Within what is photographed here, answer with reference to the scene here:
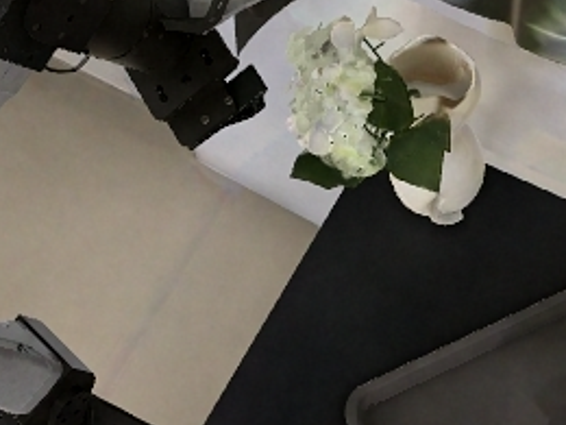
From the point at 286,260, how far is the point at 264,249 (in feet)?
0.134

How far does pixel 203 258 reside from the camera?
192.9 cm

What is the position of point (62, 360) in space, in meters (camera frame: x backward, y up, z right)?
(-0.927, -0.117, -0.174)

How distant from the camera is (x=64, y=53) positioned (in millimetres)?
2046

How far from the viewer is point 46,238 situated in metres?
1.968

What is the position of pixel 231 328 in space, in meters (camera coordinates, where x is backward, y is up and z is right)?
(-1.875, -0.183, -0.081)

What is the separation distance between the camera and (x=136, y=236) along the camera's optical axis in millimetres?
1956

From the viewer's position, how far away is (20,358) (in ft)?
2.866

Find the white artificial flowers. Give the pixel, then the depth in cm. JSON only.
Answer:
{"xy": [342, 118], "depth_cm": 86.7}

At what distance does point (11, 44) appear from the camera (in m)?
0.610

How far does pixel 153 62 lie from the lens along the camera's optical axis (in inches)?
29.09

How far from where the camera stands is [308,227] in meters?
1.935
